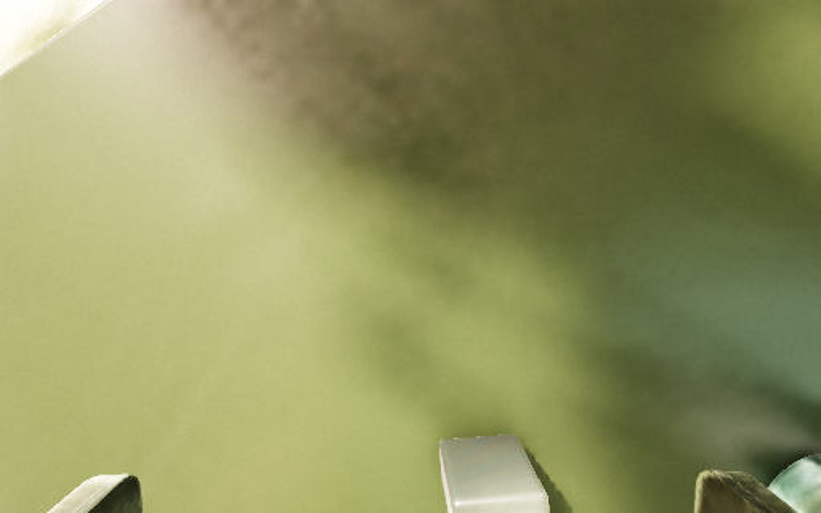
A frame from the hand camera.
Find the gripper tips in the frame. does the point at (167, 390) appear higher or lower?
Higher.

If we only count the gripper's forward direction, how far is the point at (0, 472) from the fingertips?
About 11.8 cm.

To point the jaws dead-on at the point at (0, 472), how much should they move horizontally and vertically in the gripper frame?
Left by 19.2 cm; down by 7.1 cm.

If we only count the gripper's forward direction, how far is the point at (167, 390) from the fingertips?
About 11.8 cm.

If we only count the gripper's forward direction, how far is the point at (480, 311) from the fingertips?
About 12.1 cm.

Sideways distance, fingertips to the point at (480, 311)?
Right by 3.1 cm.

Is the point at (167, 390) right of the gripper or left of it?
Left.

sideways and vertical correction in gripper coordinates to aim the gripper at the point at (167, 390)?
Left by 11.2 cm; down by 3.1 cm.

